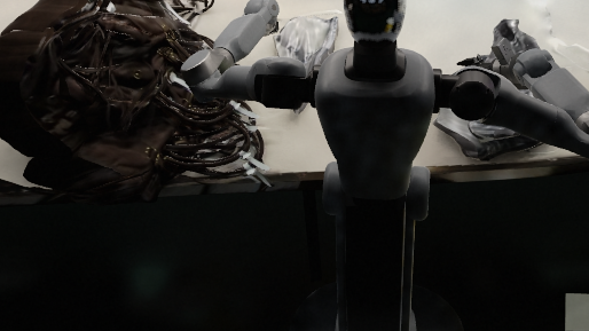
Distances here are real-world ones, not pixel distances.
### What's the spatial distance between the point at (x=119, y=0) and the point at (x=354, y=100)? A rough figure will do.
Roughly 1.1 m.

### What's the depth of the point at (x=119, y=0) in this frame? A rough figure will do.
Roughly 2.9 m.

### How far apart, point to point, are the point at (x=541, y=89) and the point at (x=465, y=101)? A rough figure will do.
Roughly 0.3 m.

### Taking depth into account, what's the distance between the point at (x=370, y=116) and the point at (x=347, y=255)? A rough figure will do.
Roughly 0.6 m.

